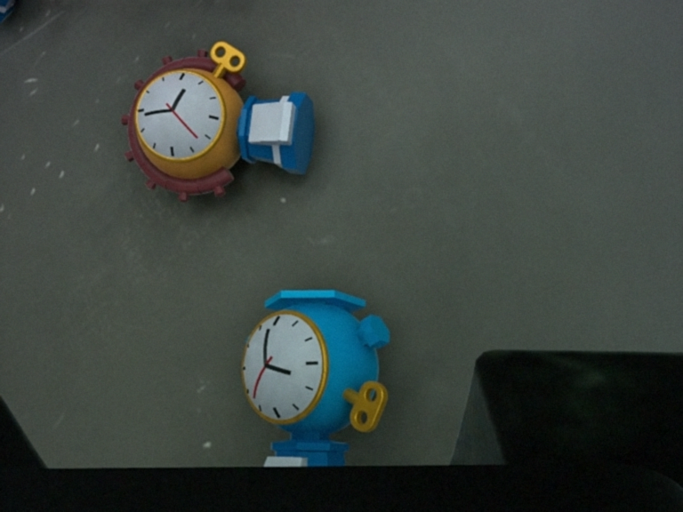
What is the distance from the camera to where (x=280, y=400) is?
0.132m

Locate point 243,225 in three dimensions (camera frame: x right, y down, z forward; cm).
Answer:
(-2.8, -0.9, 18.5)

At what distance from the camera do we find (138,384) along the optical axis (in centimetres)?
19.5

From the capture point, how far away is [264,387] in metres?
0.134

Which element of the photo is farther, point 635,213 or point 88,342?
point 88,342

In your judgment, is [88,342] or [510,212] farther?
[88,342]

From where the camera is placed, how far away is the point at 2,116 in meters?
0.220

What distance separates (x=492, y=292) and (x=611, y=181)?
0.038 metres

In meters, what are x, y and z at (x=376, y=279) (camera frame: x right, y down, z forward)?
(0.009, 0.006, 0.171)

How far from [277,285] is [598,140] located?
0.298 feet

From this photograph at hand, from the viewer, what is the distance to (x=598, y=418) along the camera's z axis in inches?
1.31

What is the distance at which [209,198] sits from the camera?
19.0 centimetres

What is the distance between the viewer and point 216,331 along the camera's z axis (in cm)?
18.7

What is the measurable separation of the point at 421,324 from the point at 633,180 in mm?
61

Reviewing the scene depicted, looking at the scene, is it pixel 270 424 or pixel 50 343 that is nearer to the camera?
pixel 270 424

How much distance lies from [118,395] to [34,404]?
33 millimetres

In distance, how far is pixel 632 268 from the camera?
15.0 centimetres
